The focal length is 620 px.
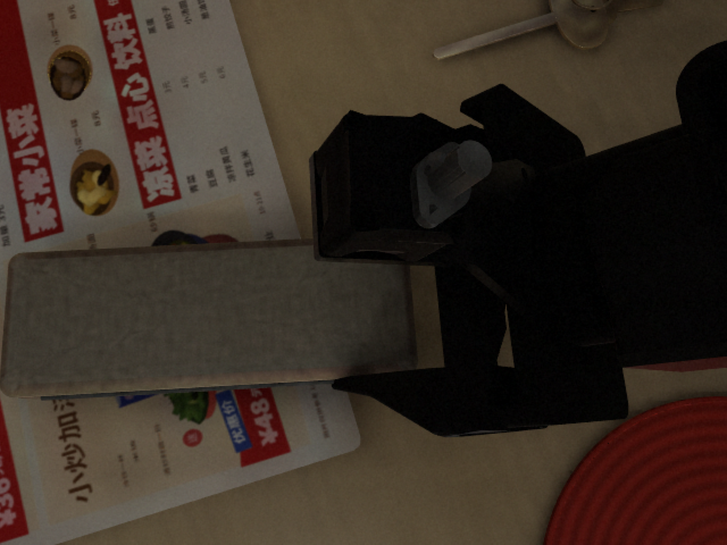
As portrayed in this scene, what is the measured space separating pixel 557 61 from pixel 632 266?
0.716 feet

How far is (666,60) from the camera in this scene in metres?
0.339

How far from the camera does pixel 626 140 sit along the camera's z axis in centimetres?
32.6

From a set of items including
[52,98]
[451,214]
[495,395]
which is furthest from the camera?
[52,98]

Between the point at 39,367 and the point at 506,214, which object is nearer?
the point at 506,214

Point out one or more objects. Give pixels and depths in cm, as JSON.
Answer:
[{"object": "grey glasses case", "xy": [340, 324], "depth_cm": 24.5}]

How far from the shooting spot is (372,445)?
284 millimetres

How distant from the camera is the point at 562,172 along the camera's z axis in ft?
0.597

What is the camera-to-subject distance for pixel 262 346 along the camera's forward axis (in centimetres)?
24.1

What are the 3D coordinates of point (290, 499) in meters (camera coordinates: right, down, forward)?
(-0.033, 0.102, 0.277)

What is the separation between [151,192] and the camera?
30.9 cm

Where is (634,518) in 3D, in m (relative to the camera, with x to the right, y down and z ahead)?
(0.119, 0.109, 0.277)

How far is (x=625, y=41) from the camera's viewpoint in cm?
34.1

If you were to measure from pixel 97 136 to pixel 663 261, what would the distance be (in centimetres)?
27.6

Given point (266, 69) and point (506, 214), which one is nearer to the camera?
point (506, 214)

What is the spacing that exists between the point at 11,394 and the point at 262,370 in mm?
97

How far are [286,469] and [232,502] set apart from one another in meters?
0.028

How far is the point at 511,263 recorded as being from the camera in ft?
0.532
